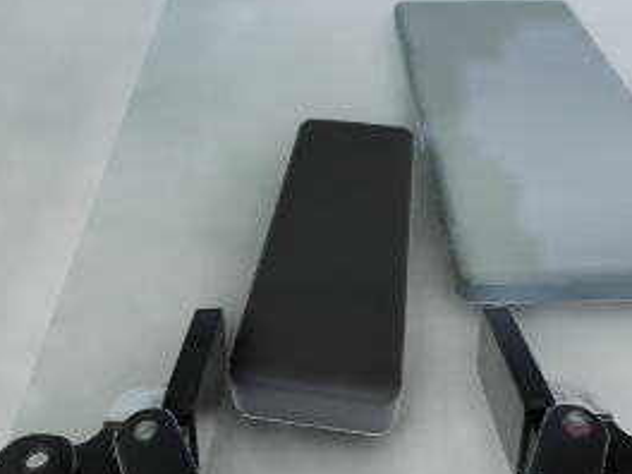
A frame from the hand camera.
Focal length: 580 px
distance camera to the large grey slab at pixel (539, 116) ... 23.6 cm
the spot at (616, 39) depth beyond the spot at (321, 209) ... 11.2 cm
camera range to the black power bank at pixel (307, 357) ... 15.7 cm
